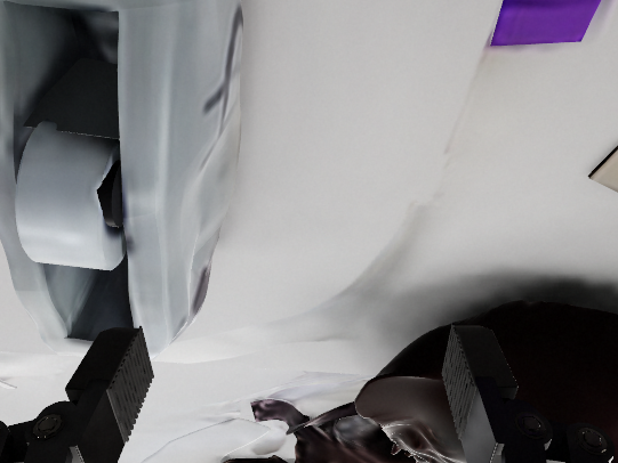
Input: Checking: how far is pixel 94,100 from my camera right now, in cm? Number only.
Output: 15.1
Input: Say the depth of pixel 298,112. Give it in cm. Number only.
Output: 20.8
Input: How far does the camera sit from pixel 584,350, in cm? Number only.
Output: 27.5
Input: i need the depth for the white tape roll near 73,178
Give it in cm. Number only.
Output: 13.9
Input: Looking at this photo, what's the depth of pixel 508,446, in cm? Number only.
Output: 8.0
